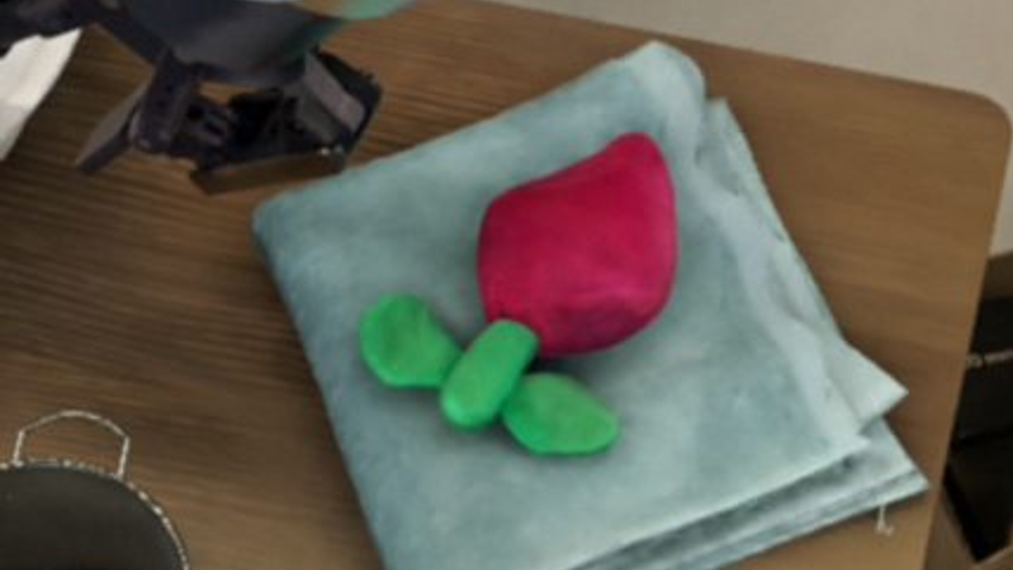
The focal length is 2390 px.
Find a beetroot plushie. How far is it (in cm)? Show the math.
Pixel: (611, 254)
Endpoints: (442, 417), (676, 213)
Apparent size = sqrt((676 - 442)^2 + (417 - 213)^2) = 310 px
True size ≈ 9.7 cm
Distance = focal length * true size / apparent size = 2390 * 9.7 / 310 = 74.8 cm
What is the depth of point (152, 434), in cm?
76.9
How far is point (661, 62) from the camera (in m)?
0.803
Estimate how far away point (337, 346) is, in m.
0.756
